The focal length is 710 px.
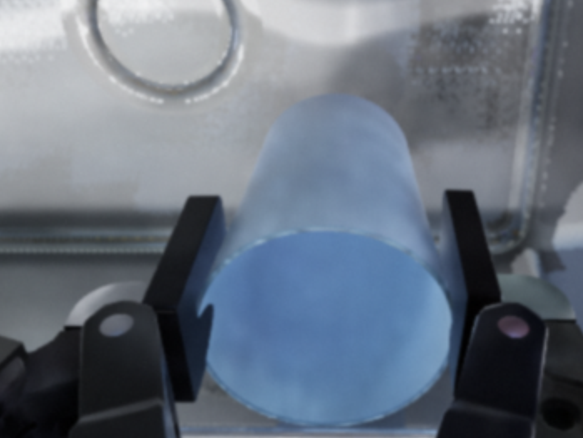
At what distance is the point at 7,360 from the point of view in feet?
0.361

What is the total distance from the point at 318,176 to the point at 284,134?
29mm

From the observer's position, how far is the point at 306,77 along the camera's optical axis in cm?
20.0

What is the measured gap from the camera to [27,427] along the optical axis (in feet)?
0.371

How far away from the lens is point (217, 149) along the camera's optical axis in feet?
0.711

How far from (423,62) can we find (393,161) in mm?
54

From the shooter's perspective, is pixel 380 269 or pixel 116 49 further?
pixel 116 49

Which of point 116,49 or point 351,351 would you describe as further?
point 116,49

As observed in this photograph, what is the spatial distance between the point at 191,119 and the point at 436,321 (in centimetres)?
10.4

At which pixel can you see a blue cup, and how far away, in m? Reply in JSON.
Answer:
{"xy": [365, 256], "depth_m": 0.181}

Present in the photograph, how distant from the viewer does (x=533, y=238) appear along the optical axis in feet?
0.690

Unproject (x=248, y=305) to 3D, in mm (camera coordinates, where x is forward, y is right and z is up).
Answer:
(158, -9, -18)

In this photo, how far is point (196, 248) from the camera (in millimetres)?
132

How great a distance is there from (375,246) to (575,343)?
0.079 meters

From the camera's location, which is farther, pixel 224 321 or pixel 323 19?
pixel 323 19

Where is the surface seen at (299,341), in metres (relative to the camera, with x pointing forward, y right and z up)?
(0.161, 0.002, -0.027)

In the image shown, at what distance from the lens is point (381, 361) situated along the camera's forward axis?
152 millimetres

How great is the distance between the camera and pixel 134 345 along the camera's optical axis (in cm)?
10.6
